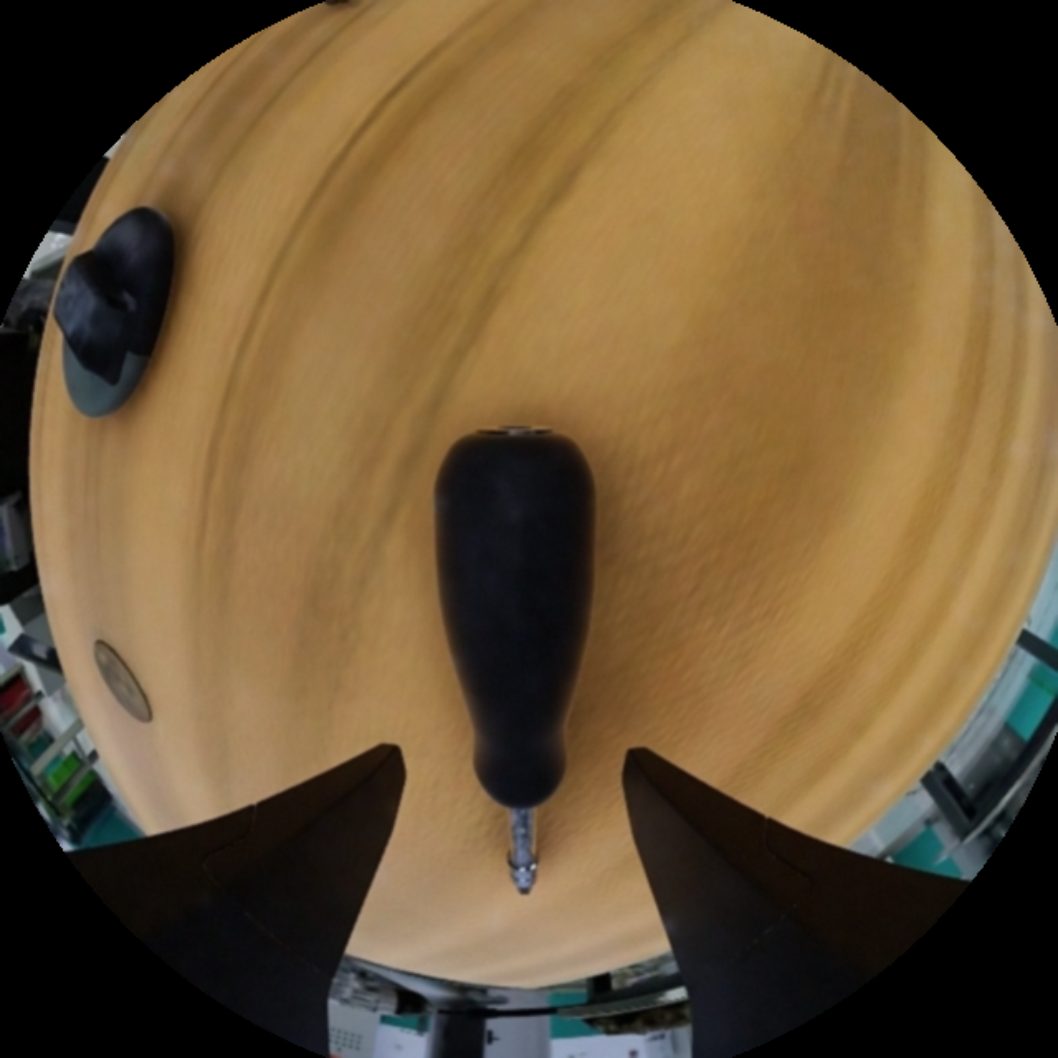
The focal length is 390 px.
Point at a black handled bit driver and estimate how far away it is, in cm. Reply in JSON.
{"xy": [505, 594], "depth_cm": 5.7}
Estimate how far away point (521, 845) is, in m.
0.102
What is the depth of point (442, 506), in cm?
6.0
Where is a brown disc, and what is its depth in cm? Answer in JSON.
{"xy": [131, 690], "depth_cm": 10.8}
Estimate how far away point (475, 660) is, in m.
0.064
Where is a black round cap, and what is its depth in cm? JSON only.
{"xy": [116, 381], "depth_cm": 6.2}
